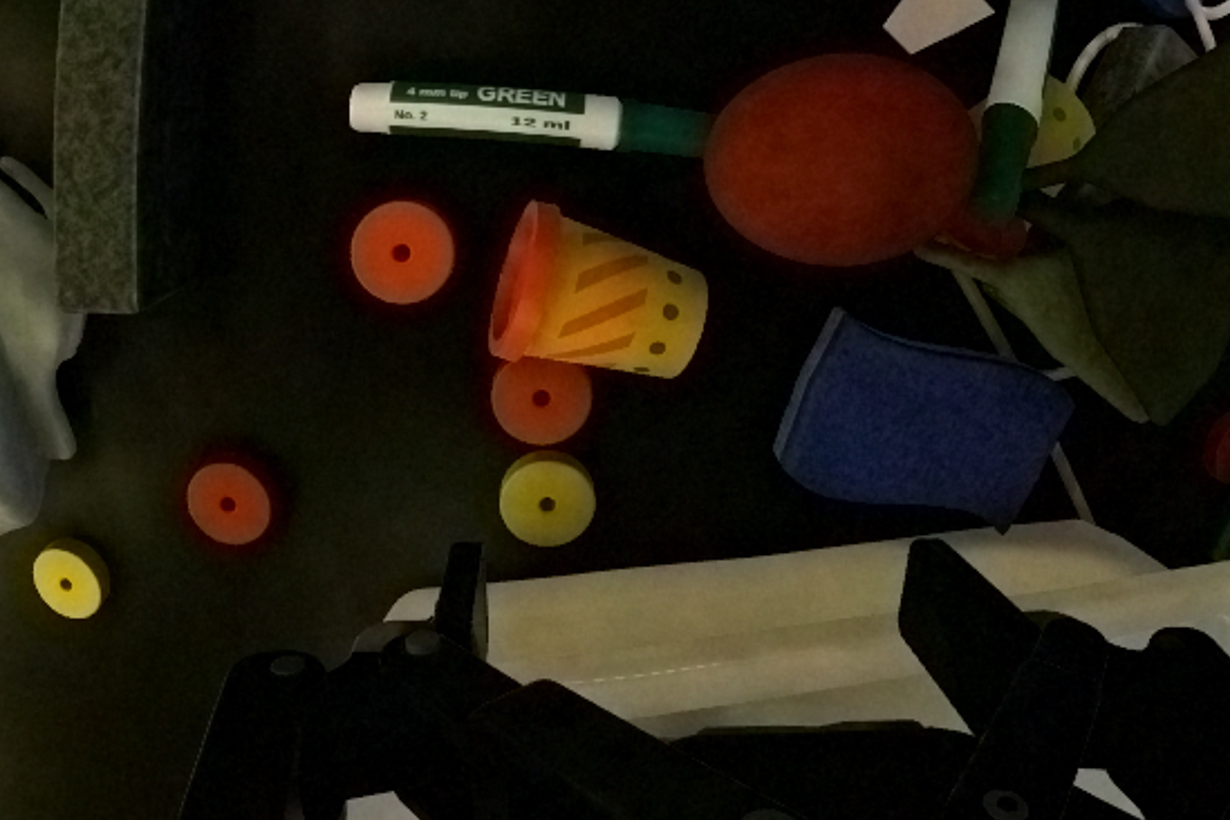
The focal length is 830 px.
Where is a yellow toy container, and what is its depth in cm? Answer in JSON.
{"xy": [583, 321], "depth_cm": 23.6}
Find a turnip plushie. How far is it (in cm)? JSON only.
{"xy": [1208, 126], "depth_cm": 16.9}
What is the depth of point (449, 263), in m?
0.259
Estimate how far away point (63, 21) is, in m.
0.175
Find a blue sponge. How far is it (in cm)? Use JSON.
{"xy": [859, 426], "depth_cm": 28.0}
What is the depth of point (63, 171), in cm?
19.6
